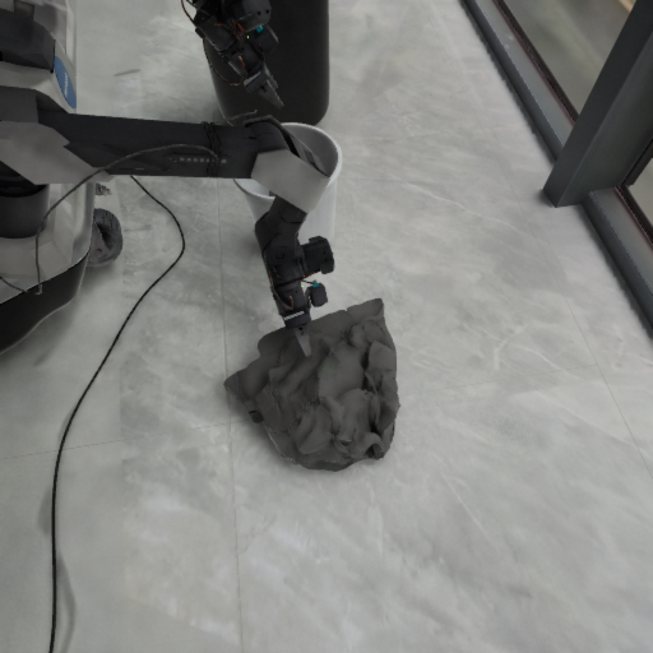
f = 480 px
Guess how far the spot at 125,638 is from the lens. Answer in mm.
~779 millimetres
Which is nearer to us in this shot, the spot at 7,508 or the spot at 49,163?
The spot at 49,163
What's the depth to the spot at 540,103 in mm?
~1355 millimetres
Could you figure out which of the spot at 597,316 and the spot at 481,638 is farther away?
The spot at 597,316
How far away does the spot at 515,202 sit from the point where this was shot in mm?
~1223 millimetres
